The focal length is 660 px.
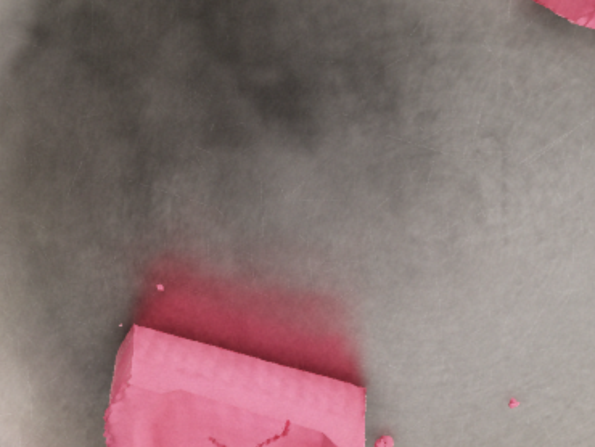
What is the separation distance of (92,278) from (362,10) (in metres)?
0.10

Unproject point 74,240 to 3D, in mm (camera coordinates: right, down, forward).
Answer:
(-57, 4, 167)

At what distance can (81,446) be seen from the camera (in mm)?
195

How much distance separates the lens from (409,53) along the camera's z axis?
145 millimetres

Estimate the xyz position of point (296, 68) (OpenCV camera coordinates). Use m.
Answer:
(0.000, -0.035, 0.146)

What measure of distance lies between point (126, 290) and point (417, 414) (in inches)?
3.63

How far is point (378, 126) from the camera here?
15.3 cm

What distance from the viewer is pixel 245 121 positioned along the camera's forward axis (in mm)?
152

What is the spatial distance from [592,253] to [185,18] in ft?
0.38

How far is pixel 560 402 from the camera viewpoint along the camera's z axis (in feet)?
0.64

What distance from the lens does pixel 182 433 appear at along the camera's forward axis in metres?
0.17

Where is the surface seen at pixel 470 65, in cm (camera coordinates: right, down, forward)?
(3.8, -3.5, 14.6)

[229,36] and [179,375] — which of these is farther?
[179,375]

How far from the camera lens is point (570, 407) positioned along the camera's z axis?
19.5 centimetres

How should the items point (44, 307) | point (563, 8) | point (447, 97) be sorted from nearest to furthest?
point (563, 8)
point (447, 97)
point (44, 307)

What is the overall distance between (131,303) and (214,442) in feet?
0.14

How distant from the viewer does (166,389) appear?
0.16 m

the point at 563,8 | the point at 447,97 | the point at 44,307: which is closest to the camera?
the point at 563,8

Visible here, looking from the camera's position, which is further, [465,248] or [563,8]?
[465,248]

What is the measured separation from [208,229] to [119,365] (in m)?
0.04

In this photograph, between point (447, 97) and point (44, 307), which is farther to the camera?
point (44, 307)

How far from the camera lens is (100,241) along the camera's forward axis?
0.17 m

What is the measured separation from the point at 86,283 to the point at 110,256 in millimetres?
11
